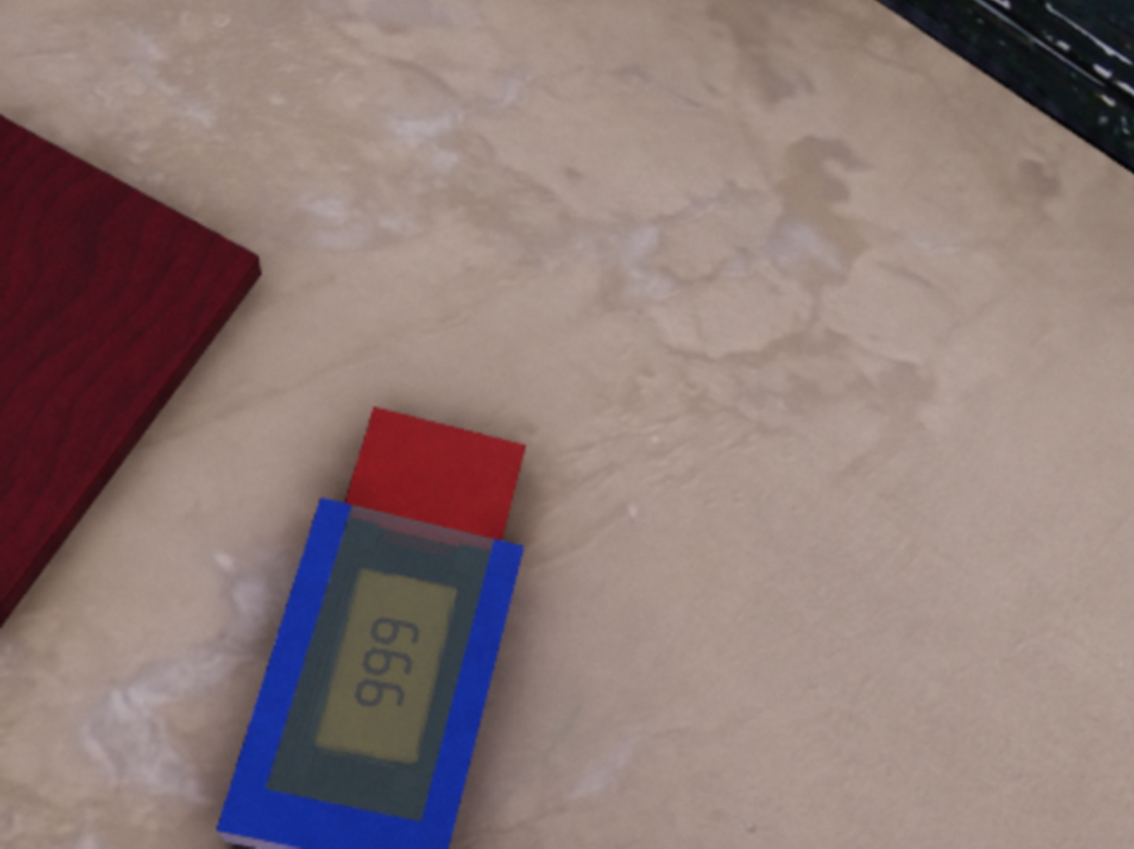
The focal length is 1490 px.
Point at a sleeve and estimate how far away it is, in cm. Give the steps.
Position in the image: (386, 688)
Endpoints: (266, 666), (479, 720)
Apparent size = √((479 − 266)² + (720 − 666)²) = 220 px
True size ≈ 4.6 cm
Depth = focal length × true size / apparent size = 1490 × 4.6 / 220 = 31.2 cm
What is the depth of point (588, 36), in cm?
41.5
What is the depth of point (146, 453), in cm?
34.5
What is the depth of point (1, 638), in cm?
32.3
